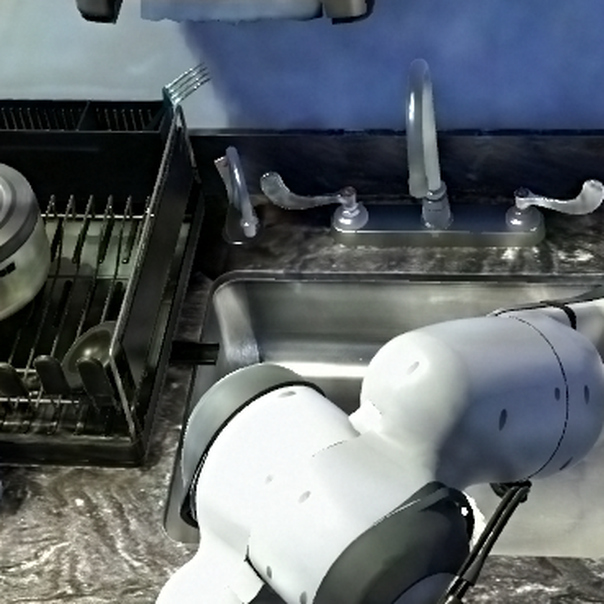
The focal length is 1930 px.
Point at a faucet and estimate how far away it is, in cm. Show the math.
Location: (503, 229)
Opposite edges: (331, 218), (543, 218)
Span in the image = 543 - 331 = 212 px
True span: about 24.9 cm
Distance = focal length * true span / span in the image = 1930 * 24.9 / 212 = 226.7 cm
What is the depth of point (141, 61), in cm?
226.3
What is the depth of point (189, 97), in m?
2.29
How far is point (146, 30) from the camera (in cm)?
223.2
